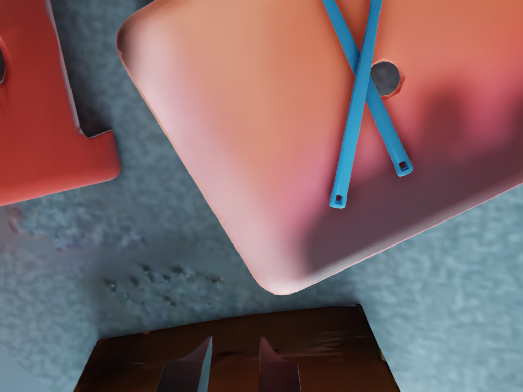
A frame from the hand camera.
In the gripper's forward direction, the gap from the tips to the blue plastic strip located at column 366, row 65 measures 67 millimeters.
From the current fingertip position, the spot at pixel column 398, row 108 is reached by moving 82 millimeters right, 89 millimeters up and 81 millimeters forward.
From the fingertips, the nearer of the spot at pixel column 453, row 135 and the spot at pixel column 254, row 334 is the spot at pixel column 453, row 135.
